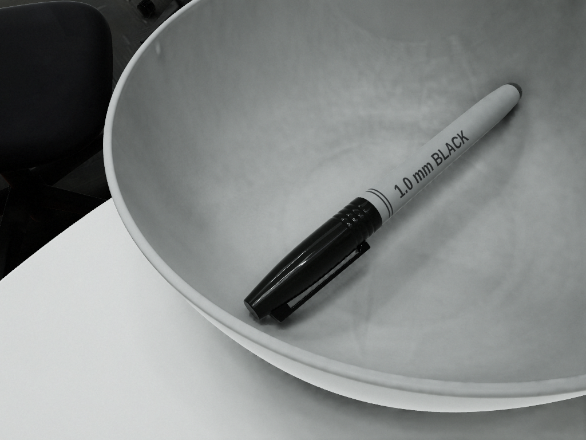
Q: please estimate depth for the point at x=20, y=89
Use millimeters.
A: 753 millimeters.
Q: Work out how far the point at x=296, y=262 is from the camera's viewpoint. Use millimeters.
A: 137 millimeters.
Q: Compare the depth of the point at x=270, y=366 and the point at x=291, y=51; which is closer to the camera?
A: The point at x=270, y=366.
